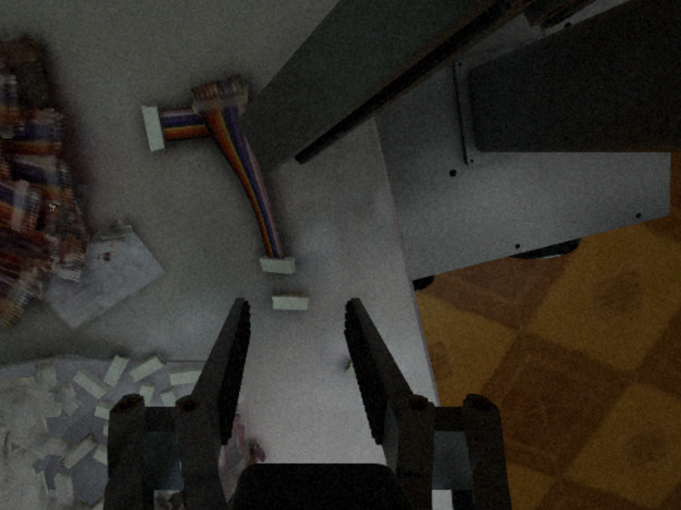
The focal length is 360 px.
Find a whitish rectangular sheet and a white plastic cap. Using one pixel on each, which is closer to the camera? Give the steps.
Whitish rectangular sheet: at (136, 267), depth ≈ 20.9 cm
White plastic cap: at (156, 130), depth ≈ 18.7 cm
Comparison: 18.7 < 20.9
Answer: white plastic cap
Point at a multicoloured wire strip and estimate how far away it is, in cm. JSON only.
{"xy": [219, 117], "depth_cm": 18.1}
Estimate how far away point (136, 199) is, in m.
0.201
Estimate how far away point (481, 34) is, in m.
0.092
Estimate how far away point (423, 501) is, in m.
0.079
